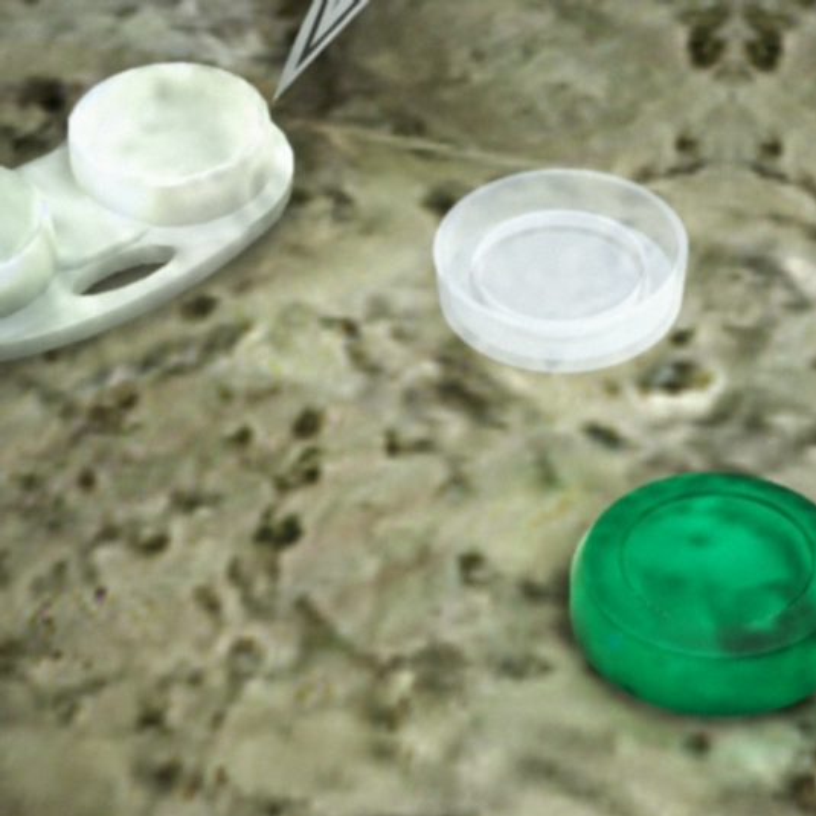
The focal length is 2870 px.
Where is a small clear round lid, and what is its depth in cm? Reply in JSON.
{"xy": [508, 299], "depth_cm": 36.7}
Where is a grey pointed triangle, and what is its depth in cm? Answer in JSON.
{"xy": [321, 25], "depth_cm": 39.8}
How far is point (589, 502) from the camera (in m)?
0.343
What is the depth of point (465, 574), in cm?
33.4
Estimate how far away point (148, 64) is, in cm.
40.6
